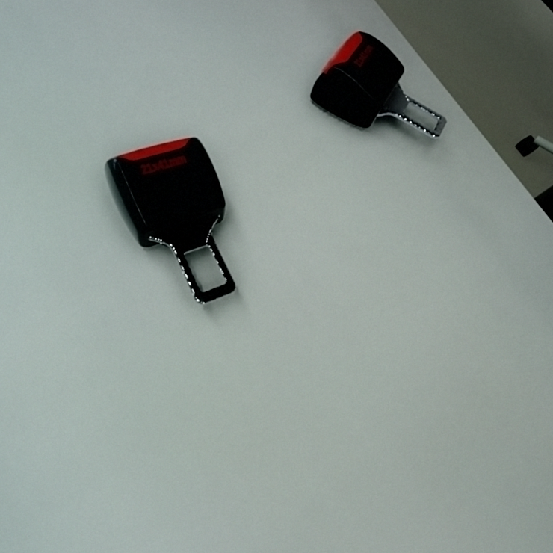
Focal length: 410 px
* **camera range to the black buckle located at <352, 87> (inches):** 9.8
* **viewer distance to point <291, 73> (inches):** 11.0
* **point-to-point distance the black buckle located at <352, 87>–point <291, 73> (inches):** 2.1
* **camera depth of point <462, 466> (inches):** 8.0
